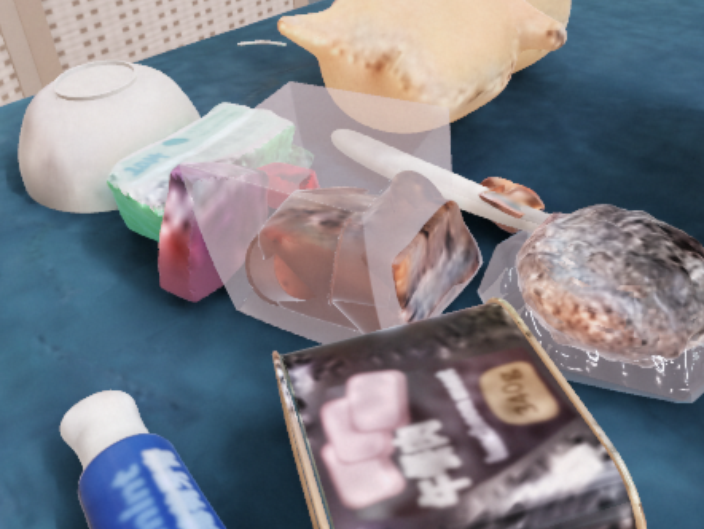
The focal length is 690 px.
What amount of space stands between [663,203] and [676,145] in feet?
0.208

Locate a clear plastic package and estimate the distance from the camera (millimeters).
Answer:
(341, 231), 243 millimeters

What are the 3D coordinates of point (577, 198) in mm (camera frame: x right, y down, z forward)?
(123, -37, 383)

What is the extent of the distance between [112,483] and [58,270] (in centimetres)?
16.7

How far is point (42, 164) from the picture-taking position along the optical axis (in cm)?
38.4

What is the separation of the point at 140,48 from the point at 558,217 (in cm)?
81.2

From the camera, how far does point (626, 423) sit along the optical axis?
0.898 feet

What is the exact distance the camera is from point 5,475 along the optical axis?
265 mm

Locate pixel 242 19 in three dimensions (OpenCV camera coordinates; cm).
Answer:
(-17.8, -39.9, 107.7)

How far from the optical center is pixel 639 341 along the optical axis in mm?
265

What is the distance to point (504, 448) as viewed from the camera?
208mm

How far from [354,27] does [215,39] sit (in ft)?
0.790

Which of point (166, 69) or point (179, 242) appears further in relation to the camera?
point (166, 69)

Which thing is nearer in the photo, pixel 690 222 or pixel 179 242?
pixel 179 242

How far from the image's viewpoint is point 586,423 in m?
0.214

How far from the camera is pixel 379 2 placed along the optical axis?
384 millimetres

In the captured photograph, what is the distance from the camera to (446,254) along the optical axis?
31.0 cm

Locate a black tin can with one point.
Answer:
(392,427)

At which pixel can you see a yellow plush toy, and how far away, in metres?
(457, 51), 0.364 metres

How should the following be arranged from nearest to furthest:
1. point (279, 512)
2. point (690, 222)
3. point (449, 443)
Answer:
1. point (449, 443)
2. point (279, 512)
3. point (690, 222)
